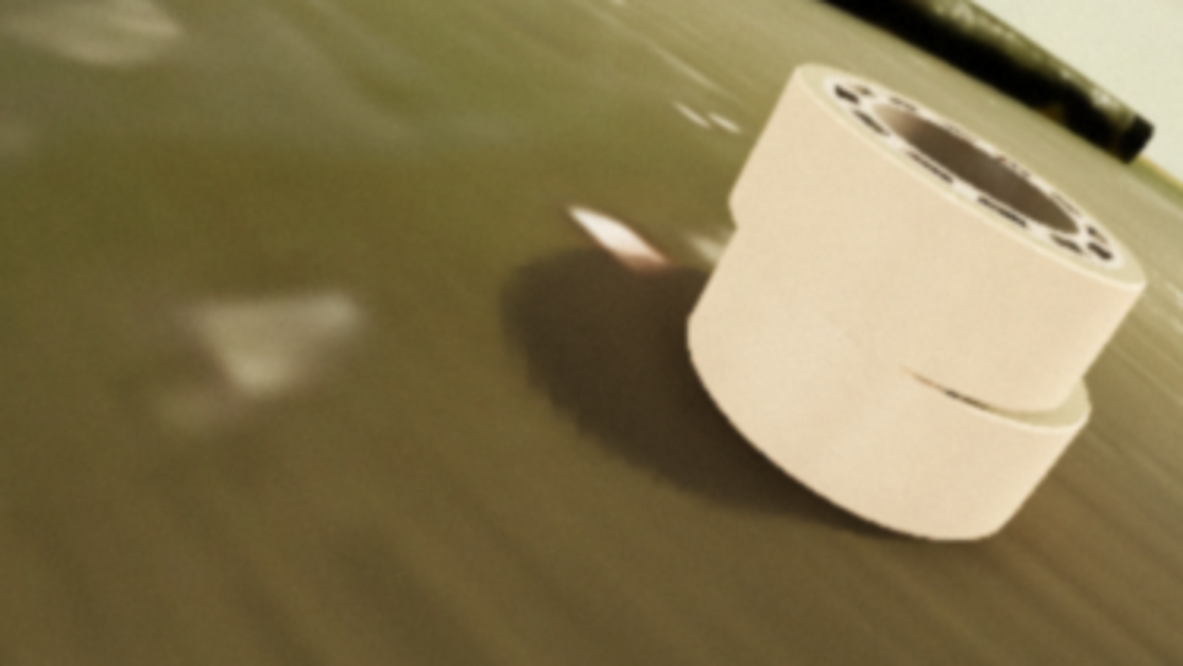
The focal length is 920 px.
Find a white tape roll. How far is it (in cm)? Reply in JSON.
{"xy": [988, 320], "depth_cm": 7.6}
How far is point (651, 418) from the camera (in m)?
0.084
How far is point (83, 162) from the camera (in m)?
0.074
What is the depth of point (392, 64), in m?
0.130
